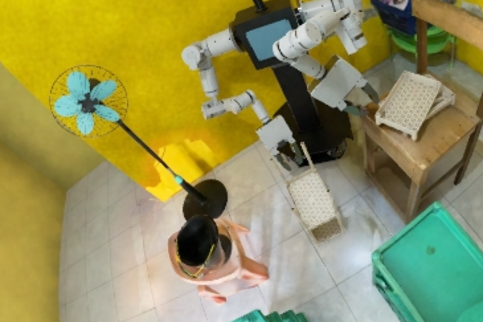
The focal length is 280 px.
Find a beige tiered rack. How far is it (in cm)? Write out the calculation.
Pixel: (312, 194)
Edge pixels: (294, 203), (325, 187)
Size in pixels = √((325 - 294)² + (203 - 187)²) = 35 px
True size ≈ 19.1 cm
Depth = focal length · true size / size in pixels = 280 · 19.1 / 35 = 152.8 cm
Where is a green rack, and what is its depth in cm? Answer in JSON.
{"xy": [441, 285], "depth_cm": 69.0}
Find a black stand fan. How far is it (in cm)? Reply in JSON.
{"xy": [200, 196], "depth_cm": 198.7}
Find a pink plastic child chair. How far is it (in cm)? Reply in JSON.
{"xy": [230, 251], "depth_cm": 145.9}
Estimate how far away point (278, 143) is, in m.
1.403
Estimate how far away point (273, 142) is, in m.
1.414
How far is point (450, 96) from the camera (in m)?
0.990
